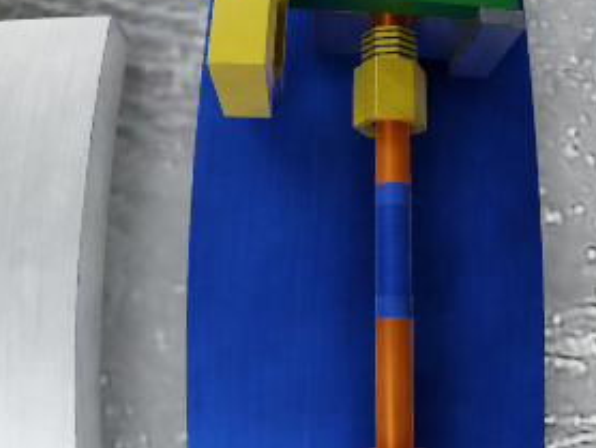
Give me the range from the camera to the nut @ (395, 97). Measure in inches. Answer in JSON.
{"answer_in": 5.1}
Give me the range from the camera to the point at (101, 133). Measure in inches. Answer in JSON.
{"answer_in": 6.6}
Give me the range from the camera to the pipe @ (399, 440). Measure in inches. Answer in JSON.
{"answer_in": 4.8}
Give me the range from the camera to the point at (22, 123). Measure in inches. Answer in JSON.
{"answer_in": 6.2}
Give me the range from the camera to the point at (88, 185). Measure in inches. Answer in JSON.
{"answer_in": 6.2}
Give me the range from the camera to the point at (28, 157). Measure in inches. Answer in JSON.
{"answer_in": 6.2}
